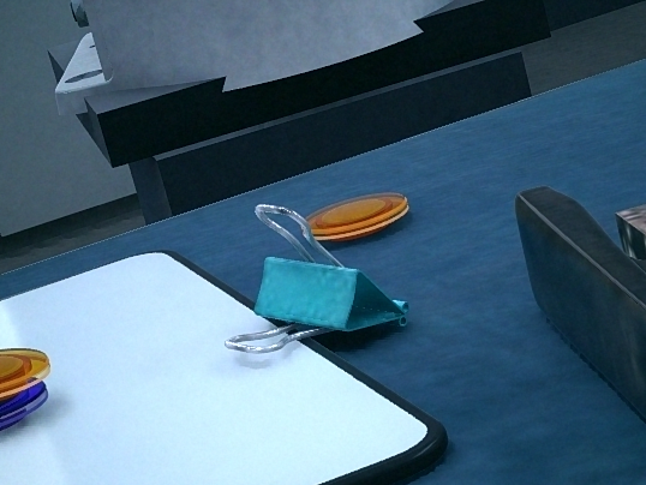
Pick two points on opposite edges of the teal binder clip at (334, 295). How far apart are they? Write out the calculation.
Actual span ≈ 3.7 cm
Edge pixels: (262, 279), (407, 313)
Span in pixels = √((407 - 262)² + (313 - 279)²) = 149 px
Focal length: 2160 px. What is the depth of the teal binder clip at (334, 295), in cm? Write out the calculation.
Distance from the camera = focal length × actual span / span in pixels = 2160 × 3.7 / 149 = 53.6 cm
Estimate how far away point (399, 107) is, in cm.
78.9
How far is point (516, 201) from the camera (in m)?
0.480
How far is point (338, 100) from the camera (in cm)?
79.3
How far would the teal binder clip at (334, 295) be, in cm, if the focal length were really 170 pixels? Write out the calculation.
Distance from the camera = focal length × actual span / span in pixels = 170 × 3.7 / 149 = 4.2 cm
